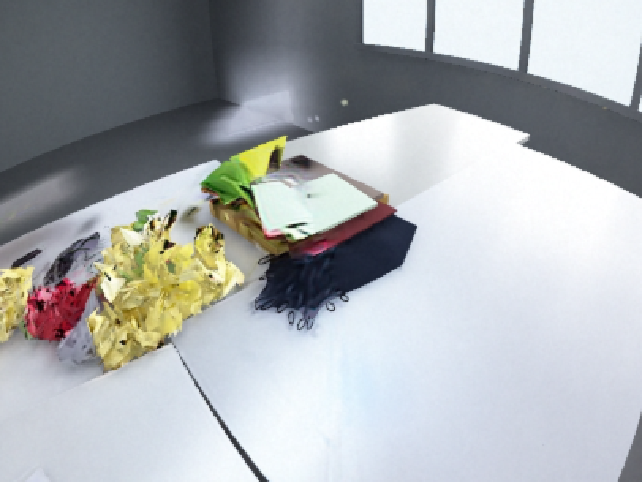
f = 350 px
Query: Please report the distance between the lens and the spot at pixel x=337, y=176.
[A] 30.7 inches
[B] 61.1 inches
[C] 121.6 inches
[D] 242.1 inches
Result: A
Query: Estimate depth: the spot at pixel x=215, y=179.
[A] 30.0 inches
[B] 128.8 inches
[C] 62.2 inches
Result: A
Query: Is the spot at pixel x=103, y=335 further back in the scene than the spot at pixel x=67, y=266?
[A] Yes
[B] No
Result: B
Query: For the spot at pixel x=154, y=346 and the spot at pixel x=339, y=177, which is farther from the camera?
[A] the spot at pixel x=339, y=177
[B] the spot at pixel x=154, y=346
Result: A
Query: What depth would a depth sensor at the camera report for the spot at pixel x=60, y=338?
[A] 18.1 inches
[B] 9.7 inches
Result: A
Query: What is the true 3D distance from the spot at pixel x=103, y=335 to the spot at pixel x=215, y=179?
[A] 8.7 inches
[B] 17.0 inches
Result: B
